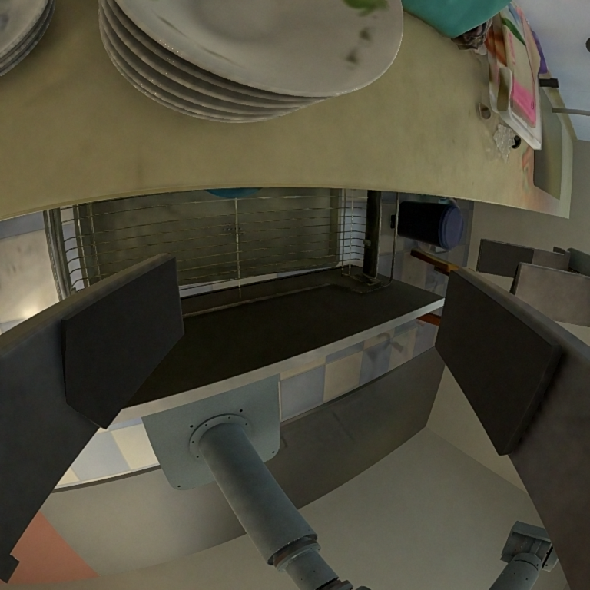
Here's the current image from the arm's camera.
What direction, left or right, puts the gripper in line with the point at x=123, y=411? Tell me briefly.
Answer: The answer is left.
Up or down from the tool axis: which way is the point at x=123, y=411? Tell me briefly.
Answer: It's down.
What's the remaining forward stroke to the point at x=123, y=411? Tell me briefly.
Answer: About 13.2 centimeters along the axis.
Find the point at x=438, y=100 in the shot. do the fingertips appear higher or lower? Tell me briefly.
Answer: The fingertips are lower in the shot.
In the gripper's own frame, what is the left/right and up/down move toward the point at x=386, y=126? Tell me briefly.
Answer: Go 8.8 centimeters to the right and 12.4 centimeters up.
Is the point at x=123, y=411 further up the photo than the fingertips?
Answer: No.
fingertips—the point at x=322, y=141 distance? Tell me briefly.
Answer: 25.0 centimeters in a straight line.
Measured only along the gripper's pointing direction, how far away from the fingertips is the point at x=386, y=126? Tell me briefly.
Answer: About 29.7 centimeters, forward only.
